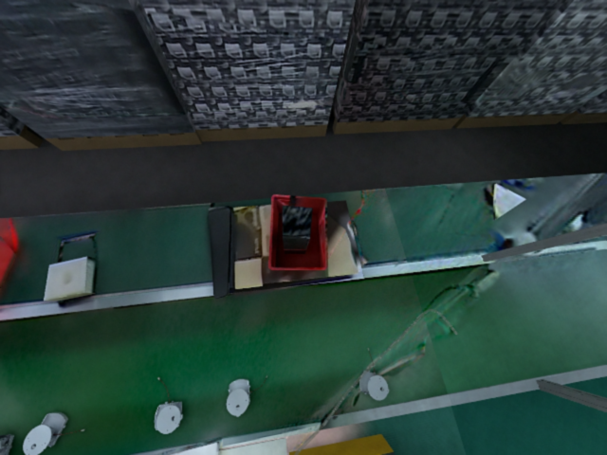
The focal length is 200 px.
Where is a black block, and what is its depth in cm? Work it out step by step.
Position in the image: (294, 227)
Opposite edges: (282, 229), (310, 229)
Size in the image = 310 − 282 = 28 px
Real size ≈ 8.4 cm
Depth = focal length × real size ÷ size in the image = 200 × 8.4 ÷ 28 = 60.0 cm
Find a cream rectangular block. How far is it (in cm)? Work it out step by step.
Position in the image: (60, 287)
Opposite edges: (66, 260), (74, 297)
Size in the image = √((74 − 66)² + (297 − 260)²) = 38 px
Real size ≈ 13.6 cm
Depth = focal length × real size ÷ size in the image = 200 × 13.6 ÷ 38 = 71.6 cm
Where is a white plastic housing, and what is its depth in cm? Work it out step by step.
Position in the image: (60, 419)
Opposite edges: (37, 426), (54, 443)
Size in the image = √((54 − 37)² + (443 − 426)²) = 24 px
Real size ≈ 6.8 cm
Depth = focal length × real size ÷ size in the image = 200 × 6.8 ÷ 24 = 56.7 cm
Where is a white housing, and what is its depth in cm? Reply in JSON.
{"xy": [164, 418], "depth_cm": 57.7}
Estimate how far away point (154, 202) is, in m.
1.660
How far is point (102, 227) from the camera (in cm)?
80.0
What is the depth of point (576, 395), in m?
0.595
